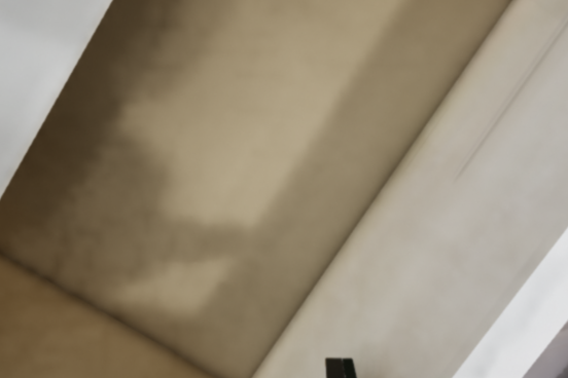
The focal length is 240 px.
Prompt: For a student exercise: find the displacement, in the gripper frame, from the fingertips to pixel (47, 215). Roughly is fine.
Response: Roughly 0.24 m to the left, 0.03 m up and 0.12 m forward.

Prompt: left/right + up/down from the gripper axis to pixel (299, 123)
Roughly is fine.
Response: Shift it 0.02 m to the left and 0.11 m up.

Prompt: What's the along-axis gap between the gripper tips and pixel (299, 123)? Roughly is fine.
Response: Pixel (299, 123) is 0.12 m ahead.

